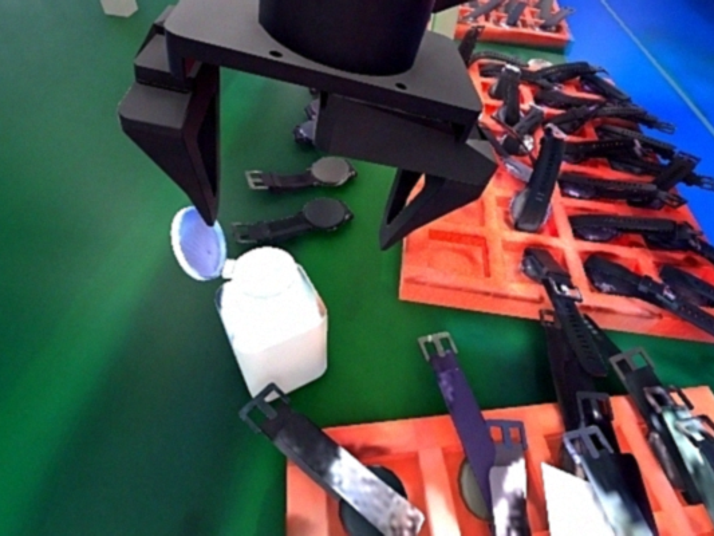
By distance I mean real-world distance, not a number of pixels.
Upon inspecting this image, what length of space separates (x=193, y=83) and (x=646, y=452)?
1.139 ft

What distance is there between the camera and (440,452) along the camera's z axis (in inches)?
10.36

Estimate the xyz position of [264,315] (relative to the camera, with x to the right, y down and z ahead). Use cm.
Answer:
(-5.4, 2.8, 24.2)

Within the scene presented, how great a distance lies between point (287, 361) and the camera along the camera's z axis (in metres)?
0.274

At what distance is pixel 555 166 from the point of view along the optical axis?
0.413m

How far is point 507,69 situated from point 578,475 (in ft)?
1.820

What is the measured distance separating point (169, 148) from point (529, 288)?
1.028 feet

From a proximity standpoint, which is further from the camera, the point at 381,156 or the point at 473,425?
the point at 473,425

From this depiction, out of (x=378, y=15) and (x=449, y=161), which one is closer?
(x=378, y=15)

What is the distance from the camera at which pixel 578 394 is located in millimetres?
280

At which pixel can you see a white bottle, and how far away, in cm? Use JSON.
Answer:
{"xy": [288, 354], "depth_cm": 26.8}

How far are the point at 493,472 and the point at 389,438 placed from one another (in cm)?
6.9

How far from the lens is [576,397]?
0.279 metres

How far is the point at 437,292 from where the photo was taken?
0.360 m

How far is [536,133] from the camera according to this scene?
528 millimetres

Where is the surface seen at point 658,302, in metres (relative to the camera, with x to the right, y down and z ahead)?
(0.274, 0.031, 0.346)

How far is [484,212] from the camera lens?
419mm

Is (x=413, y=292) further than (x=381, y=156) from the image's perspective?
Yes
